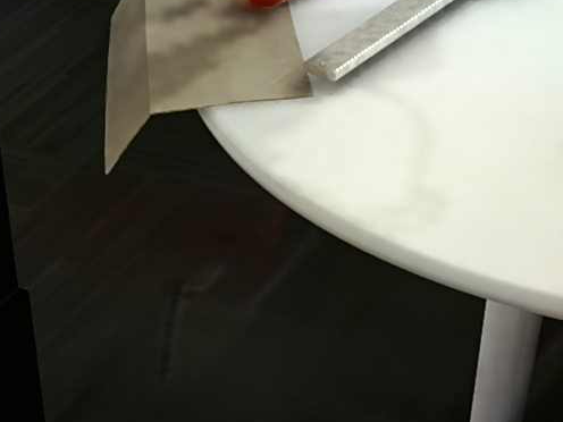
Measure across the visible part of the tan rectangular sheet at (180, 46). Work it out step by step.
Physical size: about 9.7 cm
Edges: (108, 74), (289, 5)
Apparent size = sqrt((289 - 108)^2 + (74 - 5)^2) = 194 px
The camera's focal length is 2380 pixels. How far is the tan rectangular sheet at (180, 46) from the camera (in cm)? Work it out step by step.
Distance = focal length * physical size / apparent size = 2380 * 9.7 / 194 = 119.0 cm
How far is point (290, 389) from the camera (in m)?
2.160
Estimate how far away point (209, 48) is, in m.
1.149
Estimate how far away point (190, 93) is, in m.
1.111
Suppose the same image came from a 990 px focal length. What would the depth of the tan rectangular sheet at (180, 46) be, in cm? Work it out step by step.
Distance = focal length * physical size / apparent size = 990 * 9.7 / 194 = 49.5 cm
